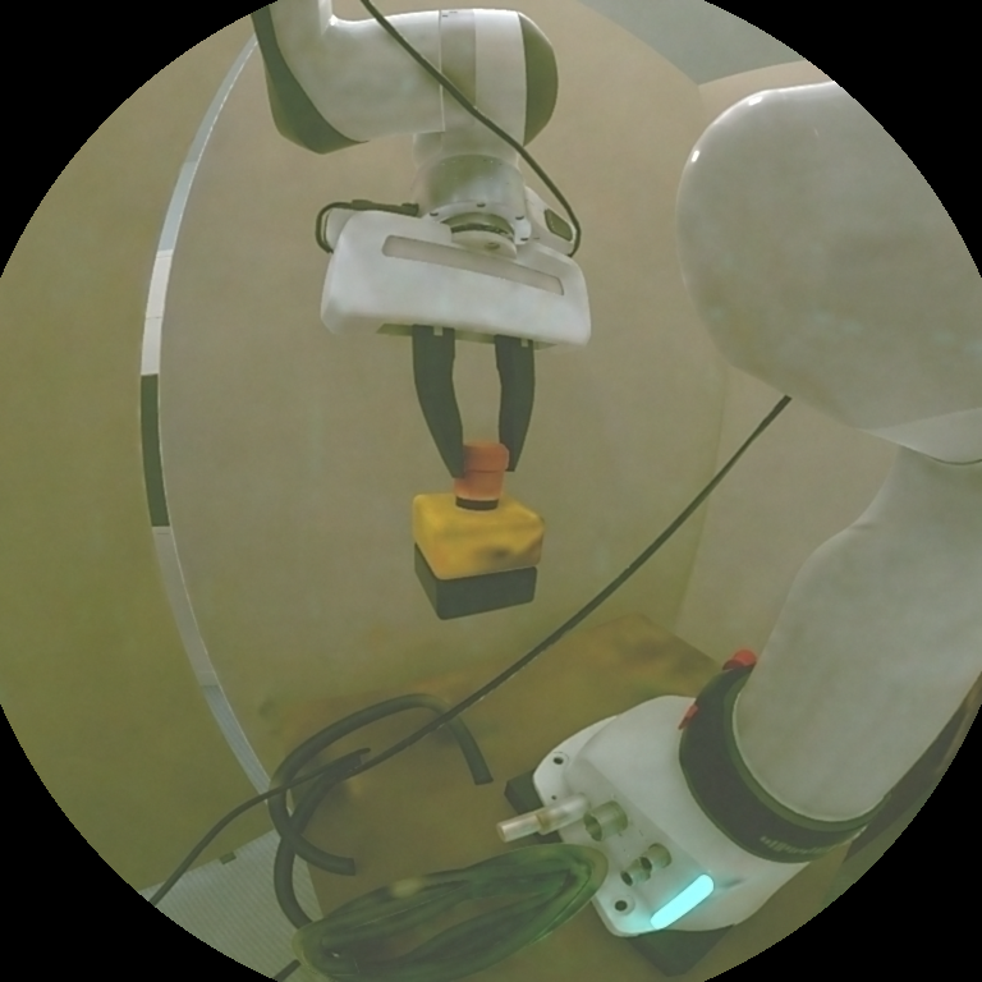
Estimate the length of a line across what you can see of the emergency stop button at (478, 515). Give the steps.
Actual size ≈ 11.1 cm
Edge pixels: (478, 441), (478, 613)
Size in the image = 613 − 441 = 172 px
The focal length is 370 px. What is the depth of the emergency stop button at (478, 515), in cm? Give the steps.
Depth = focal length × actual size / size in the image = 370 × 11.1 / 172 = 23.9 cm
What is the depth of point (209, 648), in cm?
34.3
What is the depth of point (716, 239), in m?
0.063
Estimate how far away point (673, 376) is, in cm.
53.7
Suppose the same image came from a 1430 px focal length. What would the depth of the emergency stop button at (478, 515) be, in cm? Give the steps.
Depth = focal length × actual size / size in the image = 1430 × 11.1 / 172 = 92.3 cm
